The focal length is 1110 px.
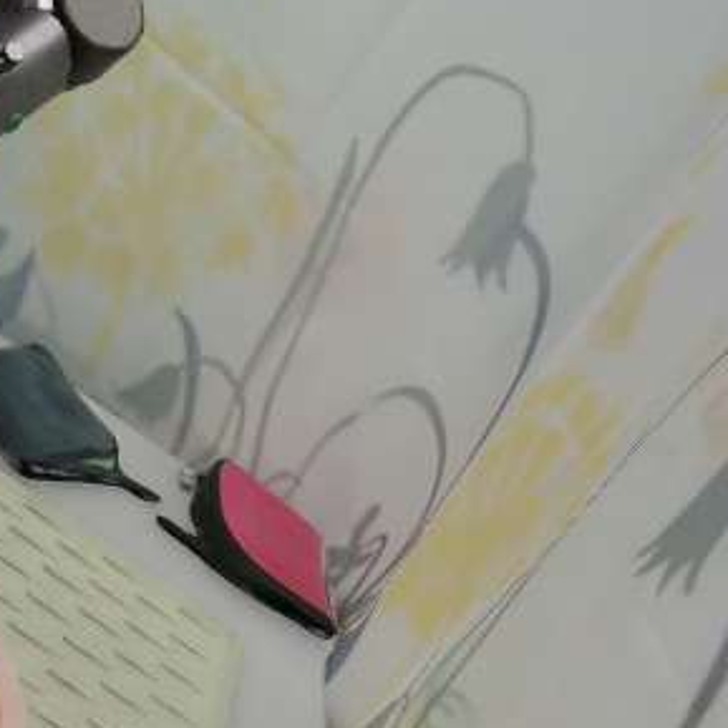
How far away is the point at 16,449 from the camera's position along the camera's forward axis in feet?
2.631

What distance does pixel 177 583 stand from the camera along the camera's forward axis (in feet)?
2.725

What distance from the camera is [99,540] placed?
787 millimetres

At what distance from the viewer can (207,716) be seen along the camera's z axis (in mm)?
695

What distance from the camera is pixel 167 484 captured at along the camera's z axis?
97.1 cm
